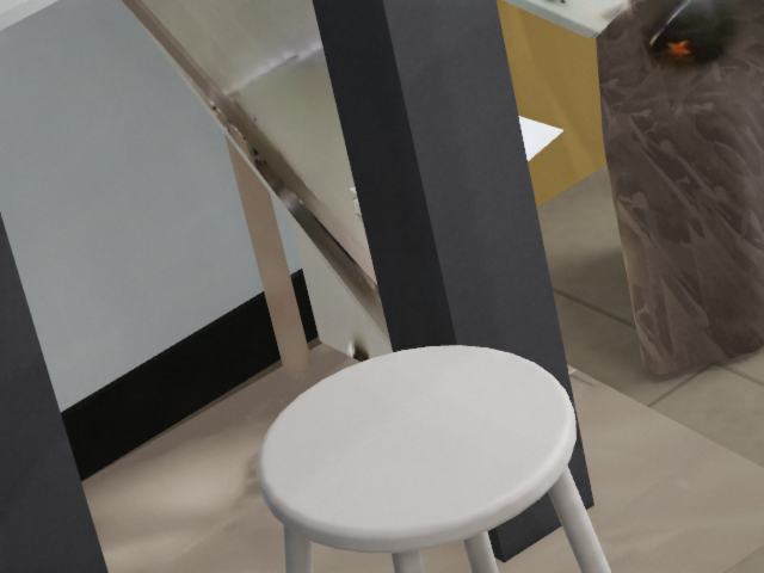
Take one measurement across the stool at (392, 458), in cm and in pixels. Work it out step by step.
Physical size ≈ 31.5 cm
Opposite edges: (257, 458), (570, 458)
Apparent size = 570 − 257 = 313 px
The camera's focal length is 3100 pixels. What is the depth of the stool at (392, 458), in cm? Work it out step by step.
Depth = focal length × physical size / apparent size = 3100 × 31.5 / 313 = 312.0 cm
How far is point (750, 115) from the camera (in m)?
3.747
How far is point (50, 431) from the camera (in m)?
3.135
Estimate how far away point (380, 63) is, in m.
3.282
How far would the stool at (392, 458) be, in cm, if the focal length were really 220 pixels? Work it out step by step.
Depth = focal length × physical size / apparent size = 220 × 31.5 / 313 = 22.1 cm
